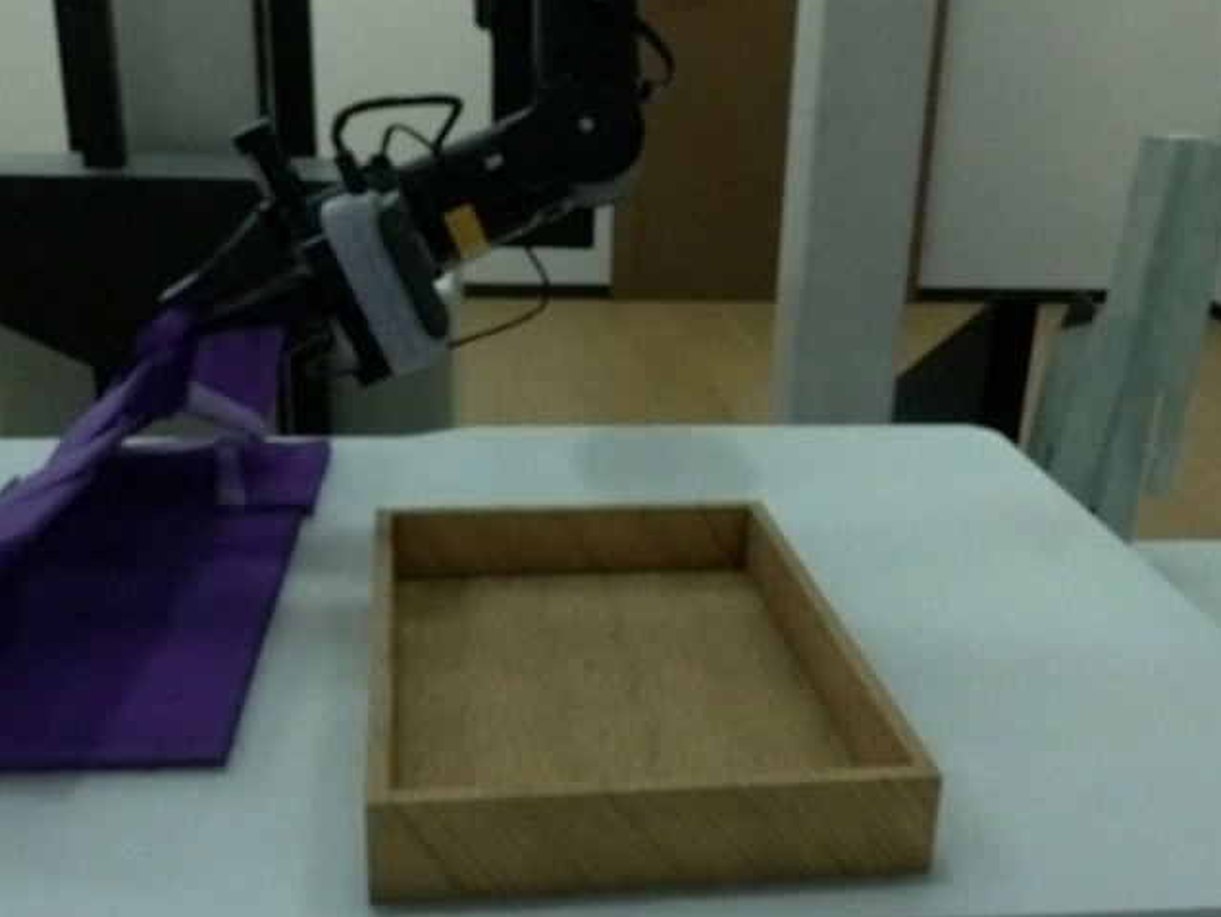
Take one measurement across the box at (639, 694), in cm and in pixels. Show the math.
Actual size: about 21.1 cm
Edge pixels: (368, 707), (883, 684)
Size in the image = sqrt((883 - 368)^2 + (707 - 684)^2) = 516 px
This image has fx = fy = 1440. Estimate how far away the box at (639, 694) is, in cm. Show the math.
Distance = focal length * actual size / size in the image = 1440 * 21.1 / 516 = 58.9 cm
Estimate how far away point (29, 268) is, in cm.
117.6
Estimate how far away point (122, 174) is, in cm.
114.2
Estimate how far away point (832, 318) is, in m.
1.60
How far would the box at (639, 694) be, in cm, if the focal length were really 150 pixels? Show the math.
Distance = focal length * actual size / size in the image = 150 * 21.1 / 516 = 6.1 cm
